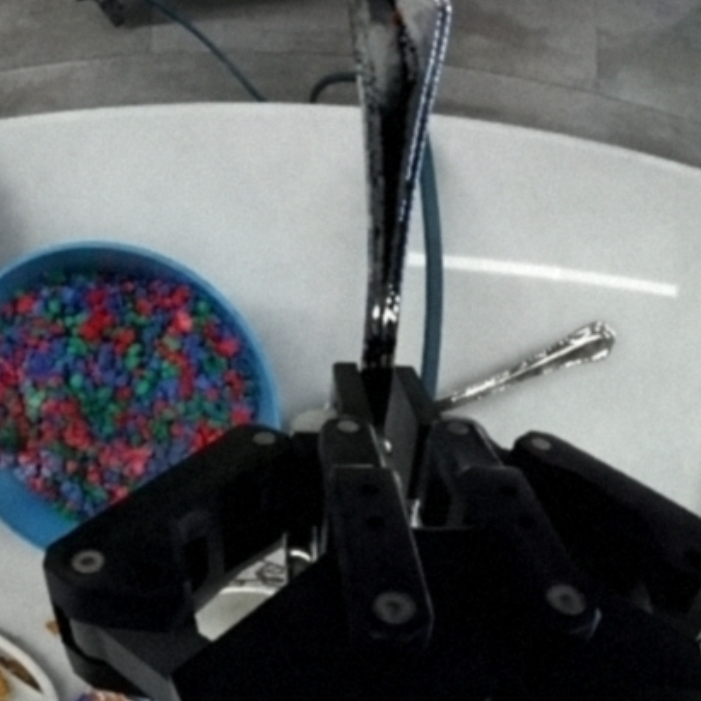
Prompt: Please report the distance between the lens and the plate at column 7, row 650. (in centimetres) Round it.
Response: Roughly 35 centimetres.

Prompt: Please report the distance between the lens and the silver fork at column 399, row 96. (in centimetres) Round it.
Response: Roughly 14 centimetres.

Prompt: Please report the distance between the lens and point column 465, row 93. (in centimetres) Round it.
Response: Roughly 112 centimetres.

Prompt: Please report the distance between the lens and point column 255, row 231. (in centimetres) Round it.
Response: Roughly 31 centimetres.

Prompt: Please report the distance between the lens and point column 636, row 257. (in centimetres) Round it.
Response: Roughly 34 centimetres.

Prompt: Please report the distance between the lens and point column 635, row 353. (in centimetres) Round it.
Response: Roughly 36 centimetres.

